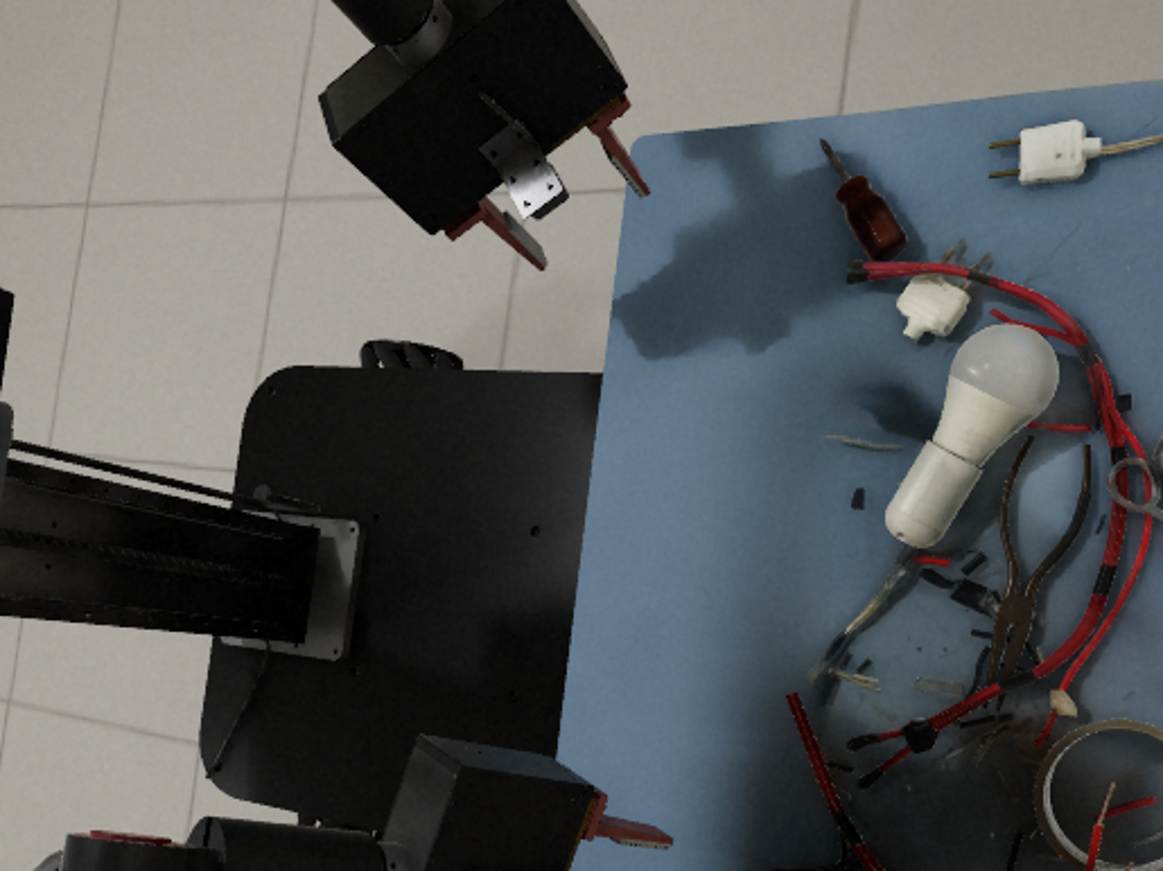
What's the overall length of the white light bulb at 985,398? Somewhere around 8.0 cm.
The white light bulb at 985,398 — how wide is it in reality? Maybe 5.4 cm.
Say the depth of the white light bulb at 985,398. Maybe 67.0 cm.
